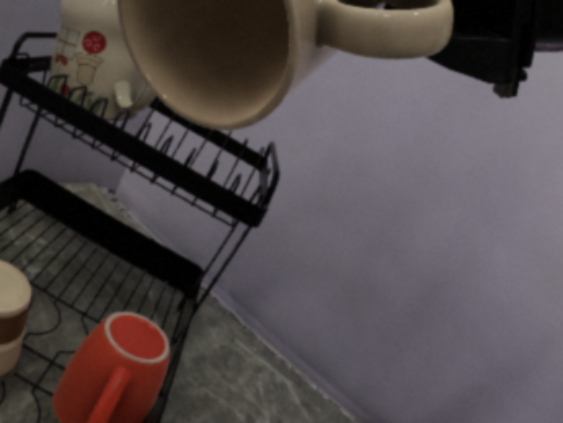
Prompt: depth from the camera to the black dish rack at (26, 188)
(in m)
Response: 0.571 meters.

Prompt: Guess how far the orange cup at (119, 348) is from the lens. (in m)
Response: 0.314 meters.

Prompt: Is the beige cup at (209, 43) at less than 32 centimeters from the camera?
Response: Yes.

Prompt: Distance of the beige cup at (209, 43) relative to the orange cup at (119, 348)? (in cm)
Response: 22.3 centimeters.

